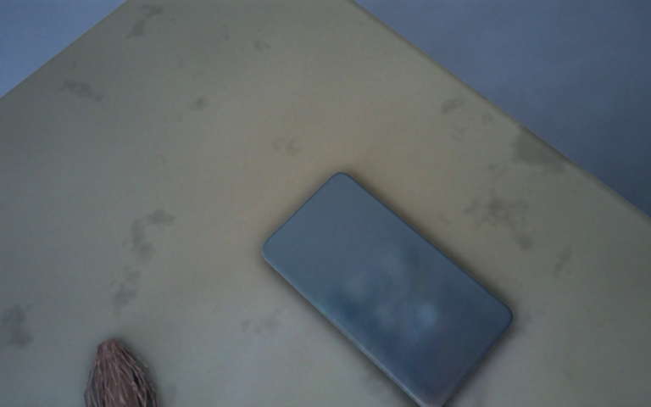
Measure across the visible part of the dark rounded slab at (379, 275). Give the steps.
True span ≈ 15.7 cm
Endpoints: (302, 203), (475, 366)
Apparent span = √((475 − 302)² + (366 − 203)²) = 238 px
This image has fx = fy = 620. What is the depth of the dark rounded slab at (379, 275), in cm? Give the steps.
Depth = focal length × true span / apparent span = 620 × 15.7 / 238 = 40.9 cm
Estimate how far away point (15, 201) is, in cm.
46.7
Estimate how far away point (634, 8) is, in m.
1.02
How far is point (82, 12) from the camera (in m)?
1.11
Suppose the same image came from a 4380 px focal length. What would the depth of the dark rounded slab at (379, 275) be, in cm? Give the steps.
Depth = focal length × true span / apparent span = 4380 × 15.7 / 238 = 288.9 cm
